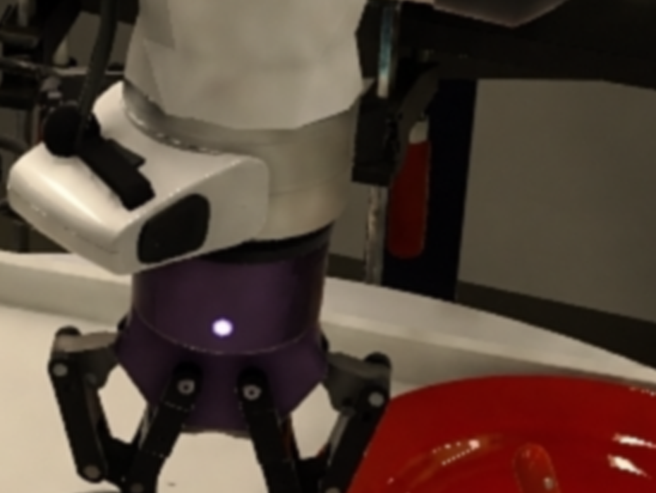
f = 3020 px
### Estimate depth: pixel [626, 424]. Measure in feet. Leave out the unit.
4.9

### Say which is nearer to the lens: pixel [161, 96] or pixel [104, 312].
pixel [161, 96]

### 6 feet — is pixel [353, 80] closer than that to the camera?
yes

### Given pixel [487, 235] and pixel [300, 171], return the one closer to the camera.
pixel [300, 171]

### How far away does pixel [547, 51] sit from the point where this was shot? Measure in feet. Leave out the unit.
5.2

### Please estimate how far pixel [300, 171] lies from pixel [487, 235]. Measure in feet. Leave out the unit.
6.6

### How far is pixel [161, 96] located from pixel [104, 312]? Measure in feet. Leave out the unit.
1.6

